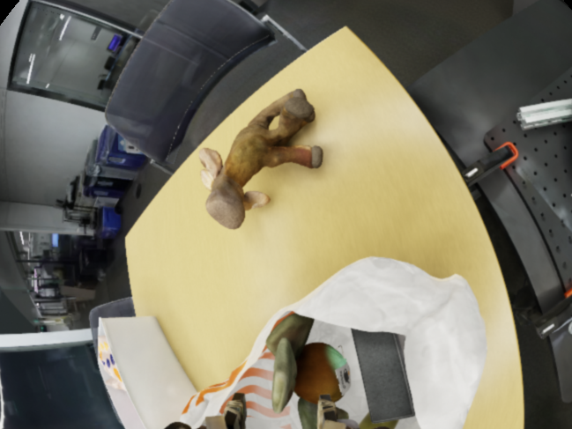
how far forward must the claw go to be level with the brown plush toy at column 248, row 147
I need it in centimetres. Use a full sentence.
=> The brown plush toy at column 248, row 147 lies ahead of the gripper tips, along the gripper axis, by 12.2 centimeters.
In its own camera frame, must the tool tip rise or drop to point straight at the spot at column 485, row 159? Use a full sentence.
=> To point right at the spot at column 485, row 159, the image-frame shift for the gripper is up.
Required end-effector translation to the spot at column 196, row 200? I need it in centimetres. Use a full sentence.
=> Expressed in the hand's own frame, the displacement to the spot at column 196, row 200 is 19.3 centimeters left, 21.0 centimeters up and 33.1 centimeters forward.
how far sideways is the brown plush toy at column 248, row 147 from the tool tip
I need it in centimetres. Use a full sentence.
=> Seen from the wrist camera, the brown plush toy at column 248, row 147 is offset from the fingertips by 4.5 centimeters left.
